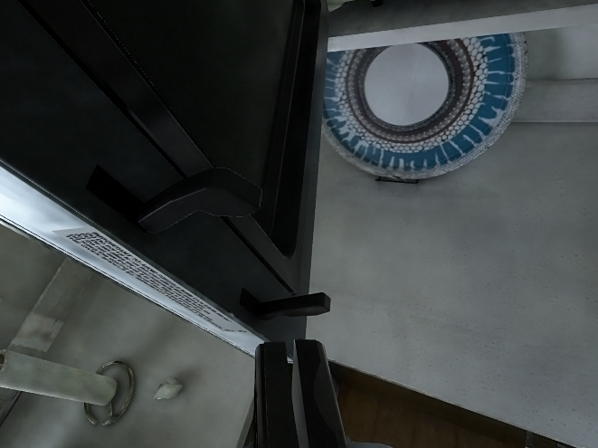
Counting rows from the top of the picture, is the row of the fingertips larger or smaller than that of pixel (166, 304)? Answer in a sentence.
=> The row number is larger for the fingertips.
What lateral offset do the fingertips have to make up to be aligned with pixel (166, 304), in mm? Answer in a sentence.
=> The lateral move that lines the hand up with pixel (166, 304) is 48 mm to the left.
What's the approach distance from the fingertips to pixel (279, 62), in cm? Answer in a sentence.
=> For the fingertips to be even with pixel (279, 62), the arm must advance 24.6 cm.
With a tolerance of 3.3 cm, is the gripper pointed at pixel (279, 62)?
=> Nope.
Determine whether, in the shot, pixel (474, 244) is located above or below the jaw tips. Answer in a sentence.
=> Pixel (474, 244) appears above the jaw tips in the shot.
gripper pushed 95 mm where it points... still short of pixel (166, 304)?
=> Nope.
